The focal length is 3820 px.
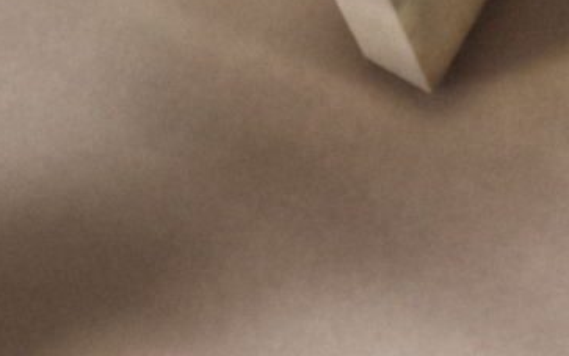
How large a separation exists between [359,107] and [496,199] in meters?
0.025

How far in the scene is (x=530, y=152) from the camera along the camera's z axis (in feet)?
1.839

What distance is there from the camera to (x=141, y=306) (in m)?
0.570

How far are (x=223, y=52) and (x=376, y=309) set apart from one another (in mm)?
45

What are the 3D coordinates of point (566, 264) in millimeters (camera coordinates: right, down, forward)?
(41, 13, 558)

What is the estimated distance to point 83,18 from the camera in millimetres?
576

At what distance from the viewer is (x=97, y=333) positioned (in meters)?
0.571

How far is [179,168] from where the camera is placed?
0.571m

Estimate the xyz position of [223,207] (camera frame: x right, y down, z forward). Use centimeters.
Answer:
(-0.9, 0.4, 56.9)

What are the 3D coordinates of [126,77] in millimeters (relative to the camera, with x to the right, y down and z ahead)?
(-24, -15, 573)

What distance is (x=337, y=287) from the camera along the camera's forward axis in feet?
1.851

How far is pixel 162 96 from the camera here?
0.572m

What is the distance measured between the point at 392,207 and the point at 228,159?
0.026 m

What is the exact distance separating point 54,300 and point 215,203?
1.12 inches

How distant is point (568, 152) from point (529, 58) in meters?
0.015

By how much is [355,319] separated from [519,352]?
0.98 inches

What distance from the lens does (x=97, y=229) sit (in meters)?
0.572

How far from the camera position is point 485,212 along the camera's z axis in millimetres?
561
